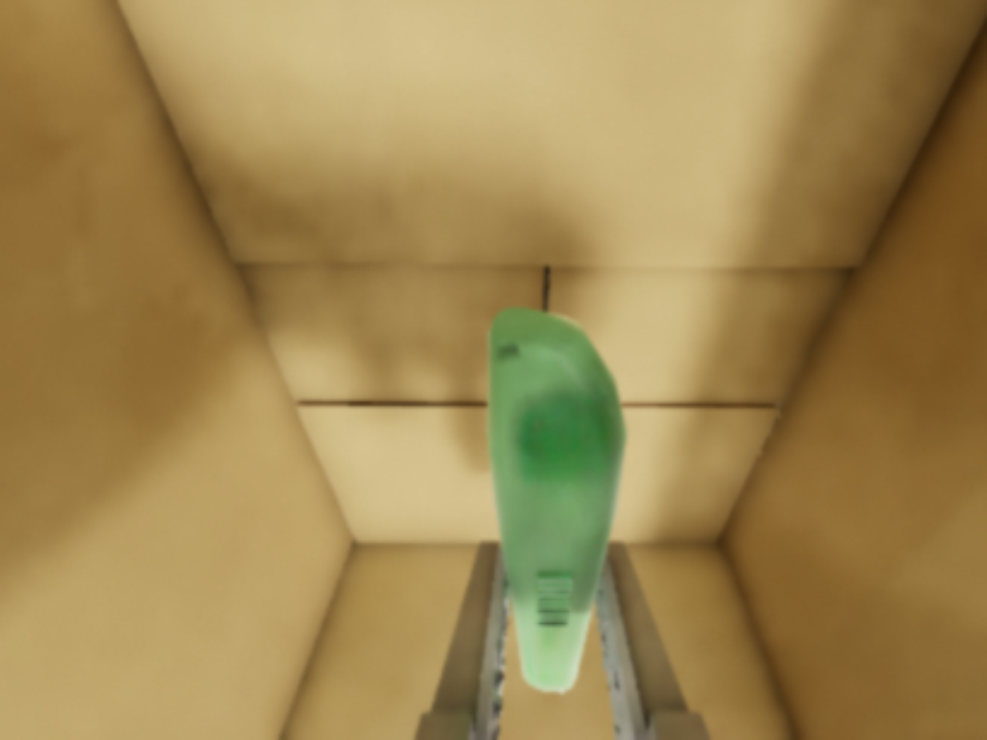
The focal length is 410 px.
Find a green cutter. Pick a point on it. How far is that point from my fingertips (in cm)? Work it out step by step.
Where the fingertips would meet: at (551, 572), depth ~ 9.9 cm
Green cutter: at (555, 532), depth ~ 7.3 cm
Forward = object depth - fingertip depth = 7.3 - 9.9 = -2.6 cm
Right of the fingertips ~ 0.0 cm
Down from the fingertips ~ -2.1 cm
Total distance = sqrt(forward**2 + right**2 + down**2) = sqrt((-2.6)**2 + 0.0**2 + (-2.1)**2) = 3.3 cm
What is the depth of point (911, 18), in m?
0.107
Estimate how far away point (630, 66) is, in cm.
11.3
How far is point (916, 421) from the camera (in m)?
0.125
